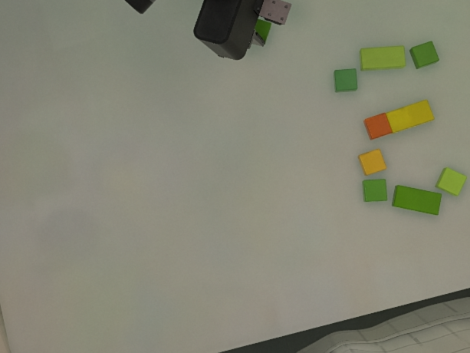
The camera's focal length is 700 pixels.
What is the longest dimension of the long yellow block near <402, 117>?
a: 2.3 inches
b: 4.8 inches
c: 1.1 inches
a
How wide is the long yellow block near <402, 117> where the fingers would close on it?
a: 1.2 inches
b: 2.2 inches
a
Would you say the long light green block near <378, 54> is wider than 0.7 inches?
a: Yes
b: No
a
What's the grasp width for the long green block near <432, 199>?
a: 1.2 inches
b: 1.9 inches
a
